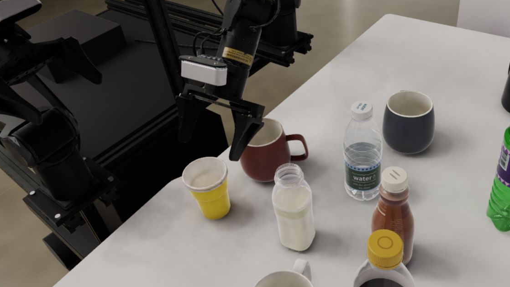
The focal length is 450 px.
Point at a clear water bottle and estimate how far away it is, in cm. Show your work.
Location: (367, 151)
Opposite edges: (342, 150), (382, 150)
Size in the image = 382 - 342 = 40 px
True size ≈ 5.9 cm
Distance from the camera = focal length × true size / size in the image = 450 × 5.9 / 40 = 66.4 cm
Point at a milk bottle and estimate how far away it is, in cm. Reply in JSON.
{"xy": [287, 181], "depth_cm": 59.2}
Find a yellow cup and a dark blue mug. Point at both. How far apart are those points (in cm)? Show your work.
Yellow cup: pixel (214, 200), depth ≈ 71.5 cm
Dark blue mug: pixel (403, 124), depth ≈ 76.3 cm
Gap across the image ≈ 33.9 cm
Depth gap = 76.3 - 71.5 = 4.8 cm
Straight-line distance = √(gap across the image² + depth gap²) = √(33.9² + 4.8²) = 34.2 cm
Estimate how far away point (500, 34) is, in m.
1.15
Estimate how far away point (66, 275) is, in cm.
69.4
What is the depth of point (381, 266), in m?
0.38
